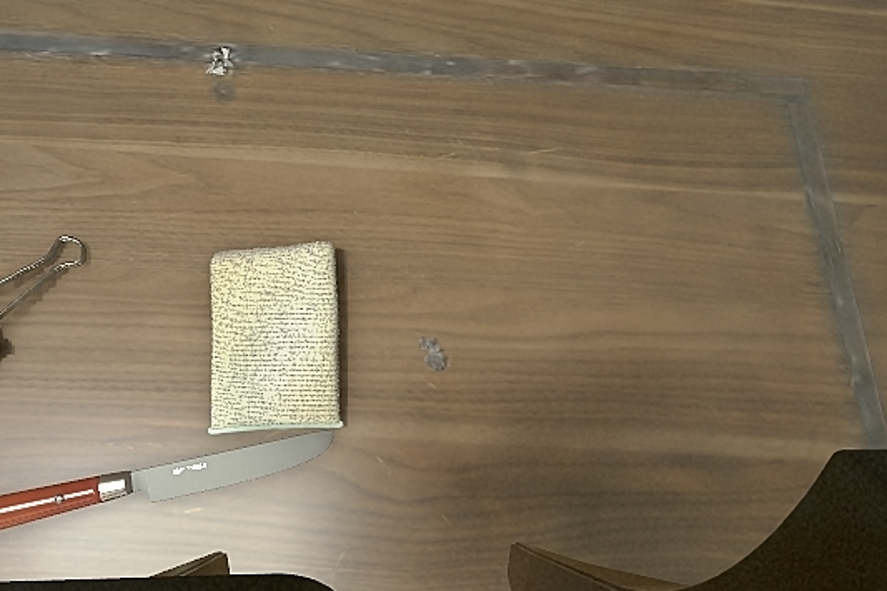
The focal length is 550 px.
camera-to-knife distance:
30 centimetres.
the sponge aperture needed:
7 centimetres.
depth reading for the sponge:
31 centimetres.
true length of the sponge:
10 centimetres.
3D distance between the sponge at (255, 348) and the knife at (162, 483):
9 centimetres.
